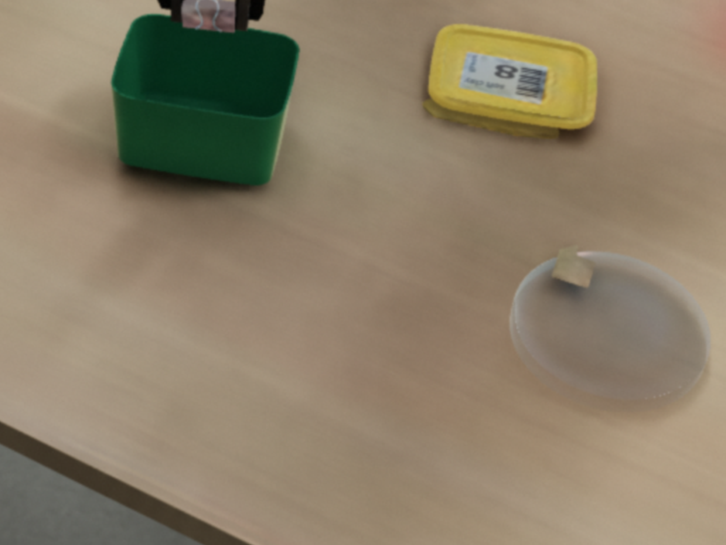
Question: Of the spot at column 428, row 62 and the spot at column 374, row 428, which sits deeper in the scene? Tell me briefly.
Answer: It's the spot at column 428, row 62.

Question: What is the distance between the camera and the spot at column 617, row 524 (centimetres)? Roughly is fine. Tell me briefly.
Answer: Roughly 76 cm.

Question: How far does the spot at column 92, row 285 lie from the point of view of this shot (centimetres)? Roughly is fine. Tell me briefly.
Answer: I'd estimate 82 cm.

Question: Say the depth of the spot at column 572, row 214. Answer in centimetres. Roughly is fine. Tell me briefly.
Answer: Close to 89 cm.

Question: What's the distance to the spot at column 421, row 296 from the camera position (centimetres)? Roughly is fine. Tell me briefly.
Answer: The depth is 84 cm.

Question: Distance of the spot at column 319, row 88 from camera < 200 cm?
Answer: Yes

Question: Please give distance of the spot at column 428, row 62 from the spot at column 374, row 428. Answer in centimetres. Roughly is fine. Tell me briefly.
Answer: Just about 26 cm.

